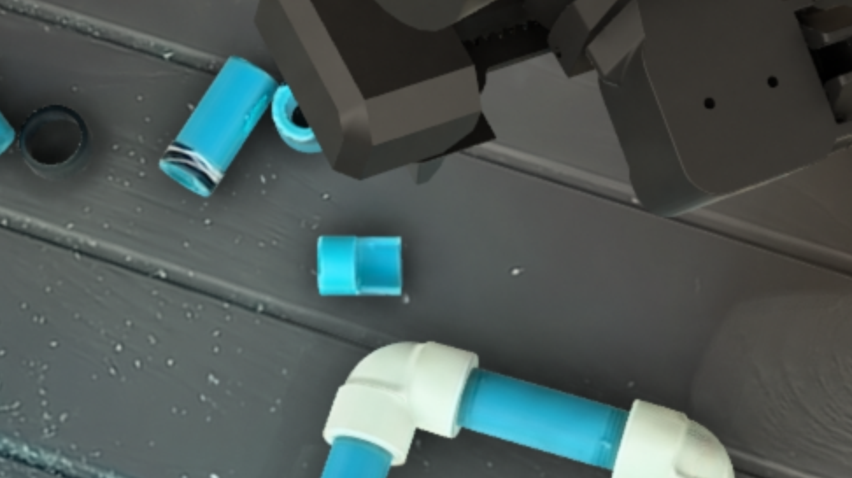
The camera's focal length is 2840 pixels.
Can I get the width of the blue pipe stub at (183, 160)?
Answer: About 2.1 centimeters.
What's the span of the blue pipe stub at (183, 160) along its longest direction?
Answer: About 5.2 centimeters.
Looking at the picture, what's the actual width of the short black cylinder at (69, 172)?
Answer: About 2.7 centimeters.
